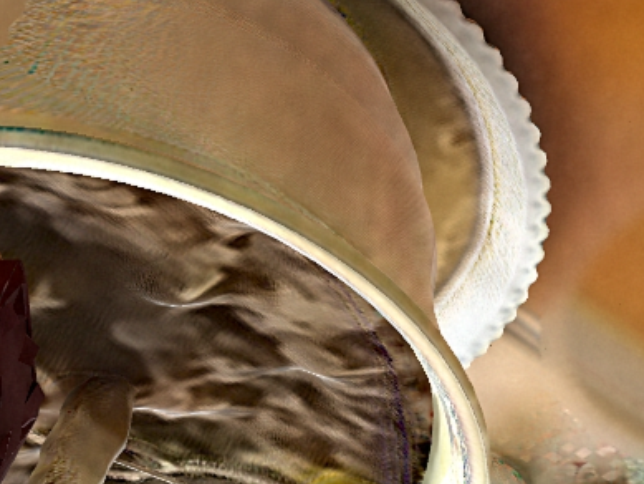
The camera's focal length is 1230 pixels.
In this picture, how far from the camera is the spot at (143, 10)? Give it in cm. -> 30.7 cm.
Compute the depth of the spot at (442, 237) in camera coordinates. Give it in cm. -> 44.3 cm.
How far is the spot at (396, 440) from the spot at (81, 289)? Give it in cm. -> 9.0 cm.
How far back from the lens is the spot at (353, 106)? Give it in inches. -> 12.7 in.
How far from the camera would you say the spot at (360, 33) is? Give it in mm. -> 389 mm.
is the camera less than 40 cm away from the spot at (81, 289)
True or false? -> True.
